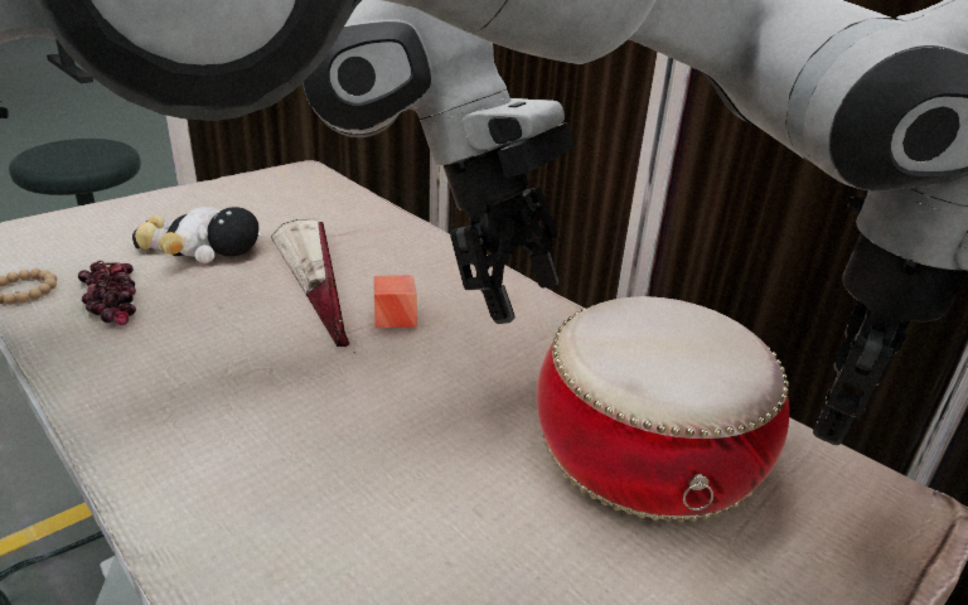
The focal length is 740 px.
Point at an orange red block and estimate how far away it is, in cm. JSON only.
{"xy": [400, 303], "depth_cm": 91.2}
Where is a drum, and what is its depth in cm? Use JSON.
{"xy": [622, 436], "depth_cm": 61.9}
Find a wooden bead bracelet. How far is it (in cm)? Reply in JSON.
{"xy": [35, 274], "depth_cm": 97.9}
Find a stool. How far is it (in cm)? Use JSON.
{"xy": [100, 161], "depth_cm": 195.9}
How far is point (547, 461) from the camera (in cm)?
73.2
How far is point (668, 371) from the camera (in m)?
0.651
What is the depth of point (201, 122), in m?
1.534
